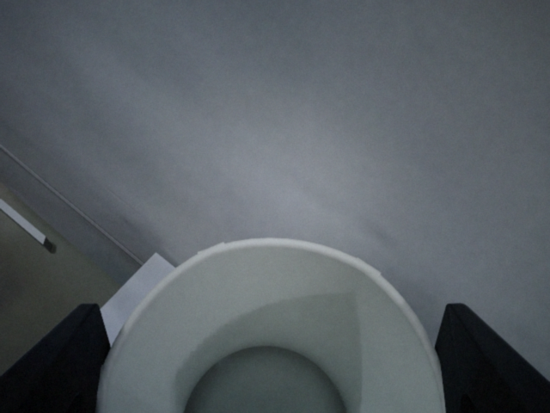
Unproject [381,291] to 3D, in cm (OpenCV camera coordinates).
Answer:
(2.1, 1.7, 10.8)

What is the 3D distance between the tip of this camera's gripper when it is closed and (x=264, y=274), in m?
0.024

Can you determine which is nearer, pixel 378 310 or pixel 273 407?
pixel 378 310

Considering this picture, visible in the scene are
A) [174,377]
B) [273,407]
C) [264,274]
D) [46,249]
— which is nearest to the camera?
[264,274]

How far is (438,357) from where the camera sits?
0.102 m

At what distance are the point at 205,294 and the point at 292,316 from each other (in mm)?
35

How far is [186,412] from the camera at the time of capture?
0.570 feet

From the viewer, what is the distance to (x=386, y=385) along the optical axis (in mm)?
130

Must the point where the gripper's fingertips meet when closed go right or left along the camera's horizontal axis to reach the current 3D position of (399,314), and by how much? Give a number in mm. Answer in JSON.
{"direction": "right", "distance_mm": 25}

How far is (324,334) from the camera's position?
153 mm

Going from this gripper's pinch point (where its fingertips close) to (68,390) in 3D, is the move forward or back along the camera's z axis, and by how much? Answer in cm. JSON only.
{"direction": "back", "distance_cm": 1.8}

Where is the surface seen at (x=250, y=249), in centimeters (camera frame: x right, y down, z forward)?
(-0.5, 0.9, 11.1)

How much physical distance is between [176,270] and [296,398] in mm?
90

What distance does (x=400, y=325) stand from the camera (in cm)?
10.9

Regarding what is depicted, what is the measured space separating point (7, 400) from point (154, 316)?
41mm

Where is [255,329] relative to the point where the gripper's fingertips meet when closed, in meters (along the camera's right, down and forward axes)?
(-0.005, 0.015, 0.064)

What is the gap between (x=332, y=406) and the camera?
0.176m

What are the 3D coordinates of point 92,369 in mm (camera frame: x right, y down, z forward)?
(-31, 28, 94)

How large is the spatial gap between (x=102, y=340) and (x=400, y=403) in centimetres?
6.6

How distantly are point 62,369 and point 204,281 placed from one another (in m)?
0.041

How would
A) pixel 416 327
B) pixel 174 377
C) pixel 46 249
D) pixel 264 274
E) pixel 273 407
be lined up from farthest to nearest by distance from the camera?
pixel 46 249
pixel 273 407
pixel 174 377
pixel 264 274
pixel 416 327

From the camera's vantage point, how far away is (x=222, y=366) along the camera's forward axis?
180mm

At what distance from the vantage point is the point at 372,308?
0.385ft

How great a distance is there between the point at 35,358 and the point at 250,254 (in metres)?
0.046

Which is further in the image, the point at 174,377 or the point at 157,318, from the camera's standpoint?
the point at 174,377

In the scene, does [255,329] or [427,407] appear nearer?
[427,407]

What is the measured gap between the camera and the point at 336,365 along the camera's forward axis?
6.49 inches
